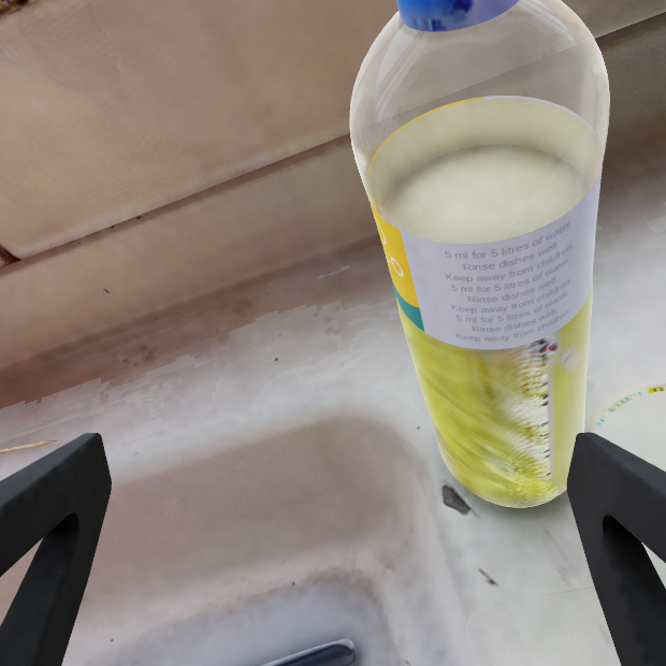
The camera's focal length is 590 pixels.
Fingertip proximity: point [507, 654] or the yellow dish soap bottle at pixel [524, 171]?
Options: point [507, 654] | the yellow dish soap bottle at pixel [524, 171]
the yellow dish soap bottle at pixel [524, 171]

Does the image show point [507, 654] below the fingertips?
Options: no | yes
yes

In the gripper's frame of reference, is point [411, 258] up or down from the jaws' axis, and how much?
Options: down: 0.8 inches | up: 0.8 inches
up: 0.8 inches

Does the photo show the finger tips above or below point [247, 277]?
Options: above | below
below

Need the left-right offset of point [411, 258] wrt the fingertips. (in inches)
right: 0.8 inches

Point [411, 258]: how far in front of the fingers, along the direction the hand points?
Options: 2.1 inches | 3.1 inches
2.1 inches

